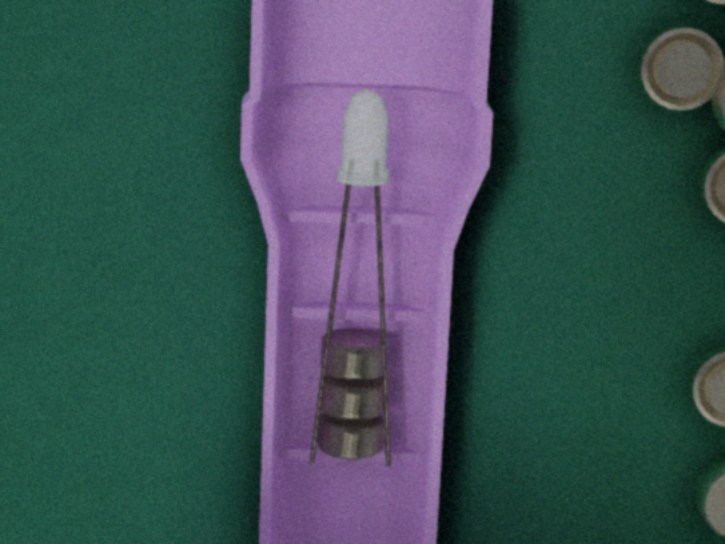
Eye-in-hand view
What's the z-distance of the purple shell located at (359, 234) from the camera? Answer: about 18.0 cm
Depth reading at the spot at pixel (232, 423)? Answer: about 18.8 cm
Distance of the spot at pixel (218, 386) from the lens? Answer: about 18.7 cm
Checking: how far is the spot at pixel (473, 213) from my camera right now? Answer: about 18.4 cm
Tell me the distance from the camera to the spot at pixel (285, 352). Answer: about 18.1 cm
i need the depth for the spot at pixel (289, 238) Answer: about 17.7 cm
